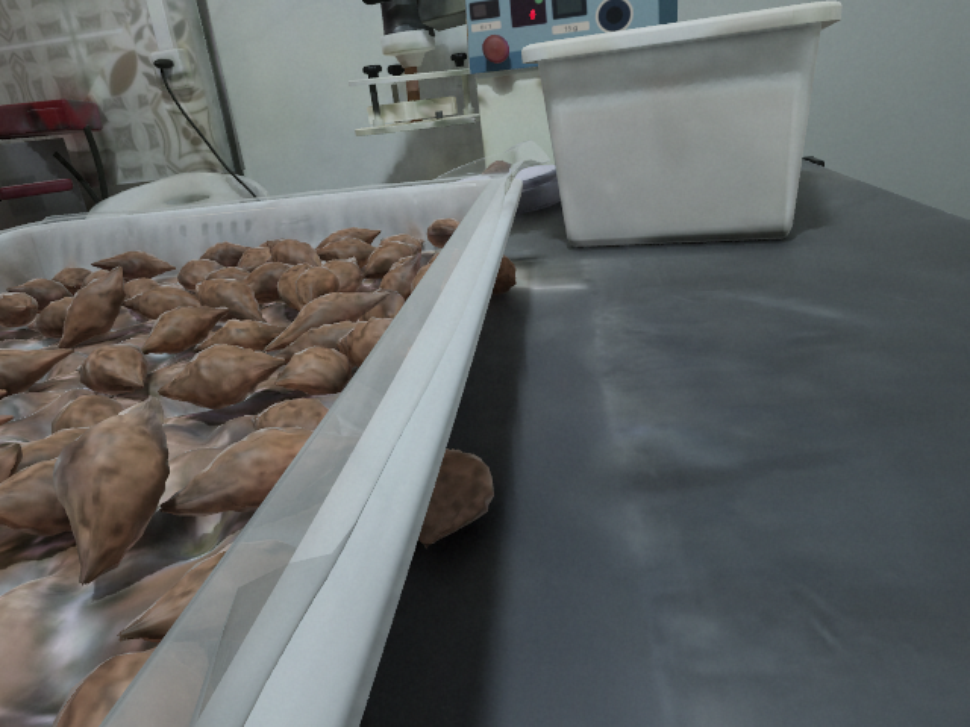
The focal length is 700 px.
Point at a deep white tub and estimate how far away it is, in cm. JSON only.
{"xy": [714, 123], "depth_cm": 51.3}
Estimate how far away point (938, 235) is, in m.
0.50
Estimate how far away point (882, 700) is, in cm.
14.7
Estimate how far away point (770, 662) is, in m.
0.16
